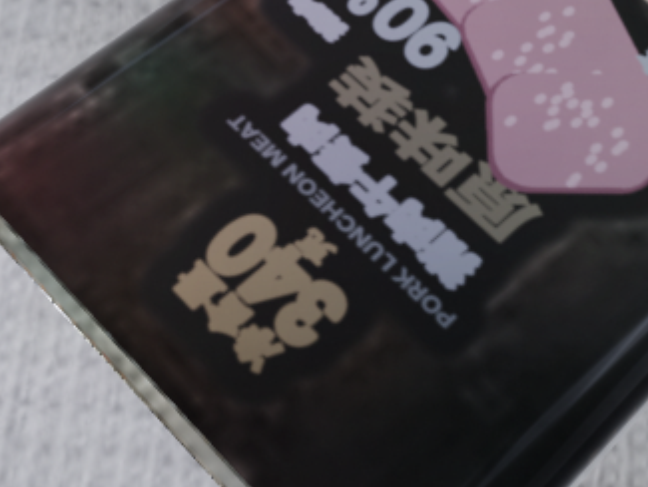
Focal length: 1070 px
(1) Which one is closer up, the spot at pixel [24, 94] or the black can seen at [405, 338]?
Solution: The black can seen at [405, 338]
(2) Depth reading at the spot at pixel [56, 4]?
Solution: Approx. 0.323m
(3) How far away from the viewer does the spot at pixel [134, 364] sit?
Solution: Approx. 0.133m
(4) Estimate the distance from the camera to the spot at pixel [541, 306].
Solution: Approx. 0.133m
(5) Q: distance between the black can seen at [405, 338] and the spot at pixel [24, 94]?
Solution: Approx. 0.215m
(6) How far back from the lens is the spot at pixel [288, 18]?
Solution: Approx. 0.154m
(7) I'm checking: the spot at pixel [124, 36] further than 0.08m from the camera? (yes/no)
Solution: Yes
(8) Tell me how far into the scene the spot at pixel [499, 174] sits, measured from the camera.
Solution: Approx. 0.141m
